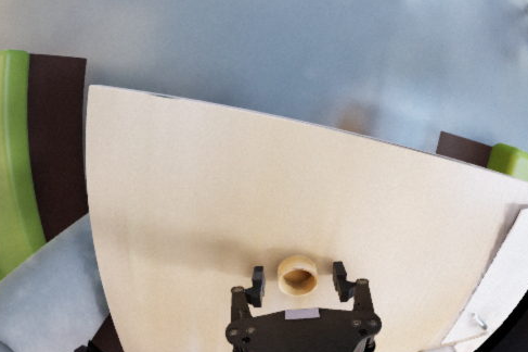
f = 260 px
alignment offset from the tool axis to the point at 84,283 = Left by 31 centimetres; down by 11 centimetres
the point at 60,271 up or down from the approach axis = Down
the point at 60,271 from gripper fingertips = 35 centimetres
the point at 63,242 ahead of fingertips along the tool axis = 10 centimetres
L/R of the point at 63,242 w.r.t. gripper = Left
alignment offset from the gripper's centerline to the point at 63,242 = Left by 38 centimetres; down by 7 centimetres
